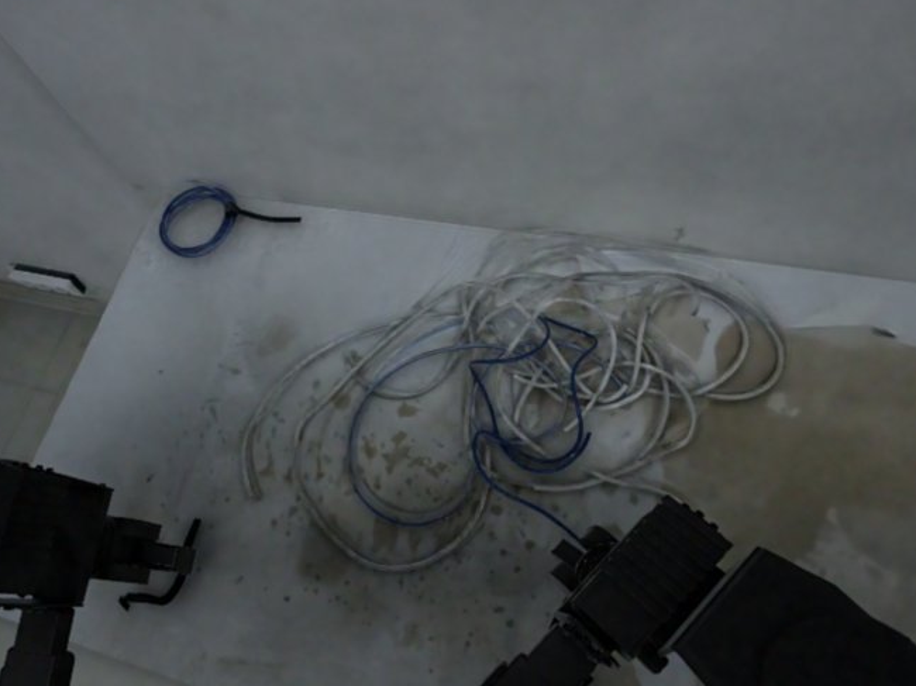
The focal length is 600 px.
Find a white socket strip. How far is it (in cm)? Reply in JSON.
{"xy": [66, 282], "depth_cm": 147.3}
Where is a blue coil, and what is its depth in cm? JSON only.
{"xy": [231, 203], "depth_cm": 83.8}
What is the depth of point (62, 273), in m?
1.49
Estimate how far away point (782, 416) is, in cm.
63.6
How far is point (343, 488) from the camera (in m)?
0.68
